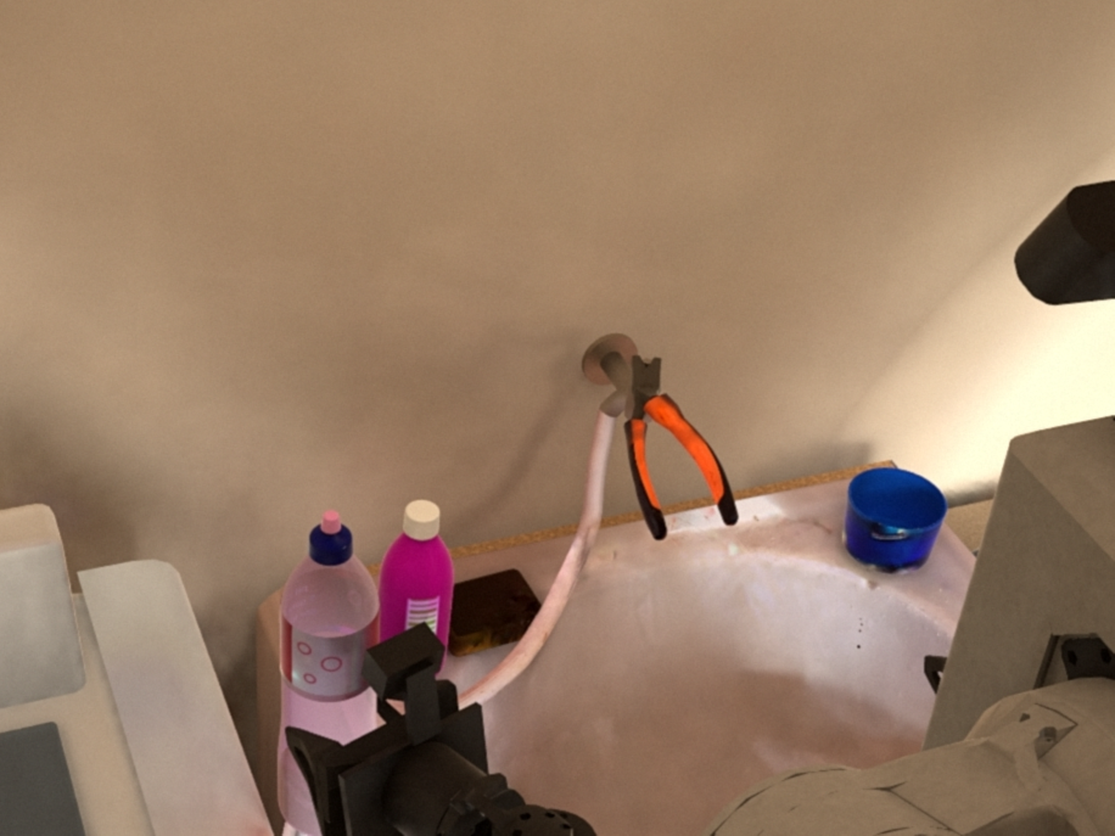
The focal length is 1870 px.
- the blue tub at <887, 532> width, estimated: 0.09 m
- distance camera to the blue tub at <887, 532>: 1.77 m
